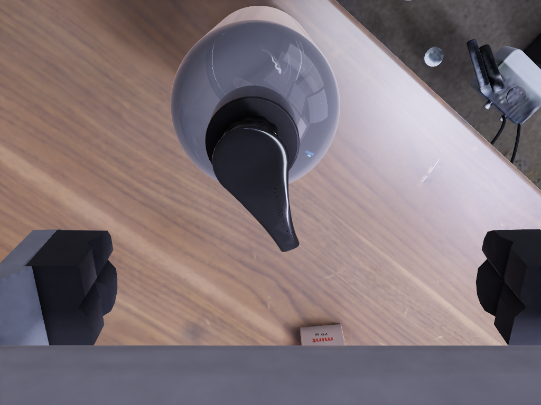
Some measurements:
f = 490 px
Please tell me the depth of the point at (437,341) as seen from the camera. The point at (437,341) sits about 413 millimeters away.
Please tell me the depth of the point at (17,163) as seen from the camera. The point at (17,163) sits about 346 millimeters away.
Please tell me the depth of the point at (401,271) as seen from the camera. The point at (401,271) sits about 385 millimeters away.
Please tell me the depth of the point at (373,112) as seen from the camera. The point at (373,112) sits about 333 millimeters away.
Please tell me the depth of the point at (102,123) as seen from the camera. The point at (102,123) sits about 335 millimeters away.
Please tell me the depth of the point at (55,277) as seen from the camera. The point at (55,277) sits about 87 millimeters away.
